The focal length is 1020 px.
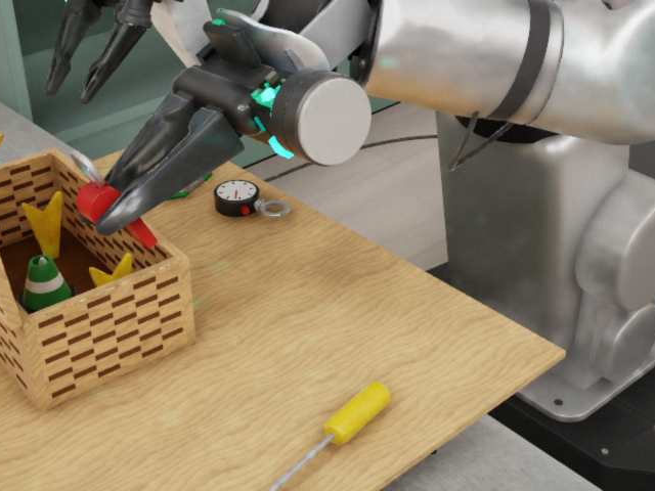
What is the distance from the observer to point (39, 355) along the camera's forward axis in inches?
21.06

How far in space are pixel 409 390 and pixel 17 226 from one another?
11.60 inches

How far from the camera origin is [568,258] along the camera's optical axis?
0.838 metres

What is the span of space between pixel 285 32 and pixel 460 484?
258 millimetres

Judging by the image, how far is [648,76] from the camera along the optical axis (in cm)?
51.5

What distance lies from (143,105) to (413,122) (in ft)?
1.719

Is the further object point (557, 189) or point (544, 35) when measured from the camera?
point (557, 189)

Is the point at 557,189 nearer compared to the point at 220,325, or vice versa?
the point at 220,325

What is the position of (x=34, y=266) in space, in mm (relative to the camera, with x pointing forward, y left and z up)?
(572, 166, -12)

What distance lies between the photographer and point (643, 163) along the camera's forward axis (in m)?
1.117

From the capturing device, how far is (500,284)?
90.1 cm

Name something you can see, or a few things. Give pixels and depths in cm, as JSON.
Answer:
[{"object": "red whistle", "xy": [87, 202], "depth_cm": 47.9}, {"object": "stopwatch", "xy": [243, 206], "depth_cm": 72.1}]

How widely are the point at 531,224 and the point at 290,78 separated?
410 millimetres

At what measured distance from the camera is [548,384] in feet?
3.064

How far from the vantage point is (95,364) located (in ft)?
1.846

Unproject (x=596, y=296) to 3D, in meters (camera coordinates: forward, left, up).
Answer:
(0.873, -0.229, -0.043)

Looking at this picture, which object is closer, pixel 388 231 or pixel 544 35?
pixel 544 35

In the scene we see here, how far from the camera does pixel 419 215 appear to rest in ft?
4.847
